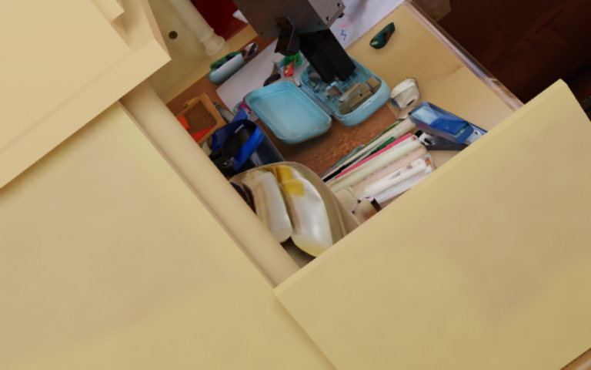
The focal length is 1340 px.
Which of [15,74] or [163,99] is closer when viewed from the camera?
[15,74]

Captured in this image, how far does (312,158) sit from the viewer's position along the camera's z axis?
173.3cm

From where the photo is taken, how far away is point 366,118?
171.9 centimetres

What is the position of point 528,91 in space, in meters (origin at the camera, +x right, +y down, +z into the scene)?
(0.534, -0.215, 3.078)

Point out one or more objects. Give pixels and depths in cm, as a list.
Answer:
- pale blue tapered container [228, 61]: 210.4 cm
- blue lanyard [233, 163]: 169.1 cm

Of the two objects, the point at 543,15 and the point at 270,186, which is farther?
the point at 543,15

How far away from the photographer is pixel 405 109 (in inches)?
65.23

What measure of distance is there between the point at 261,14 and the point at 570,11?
5.346 feet

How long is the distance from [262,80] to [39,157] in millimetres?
1056

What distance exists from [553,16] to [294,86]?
5.110 feet

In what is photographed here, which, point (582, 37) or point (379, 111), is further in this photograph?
point (582, 37)

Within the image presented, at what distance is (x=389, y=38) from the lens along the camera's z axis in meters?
1.867

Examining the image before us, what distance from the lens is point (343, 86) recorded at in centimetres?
182.5

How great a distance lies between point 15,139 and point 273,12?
83.0cm

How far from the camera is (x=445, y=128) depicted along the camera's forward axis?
4.917ft

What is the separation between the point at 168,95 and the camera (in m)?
2.217

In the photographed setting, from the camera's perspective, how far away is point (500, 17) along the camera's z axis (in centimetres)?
344.1

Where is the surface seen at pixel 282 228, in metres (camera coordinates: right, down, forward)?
(-0.013, 0.041, 1.257)
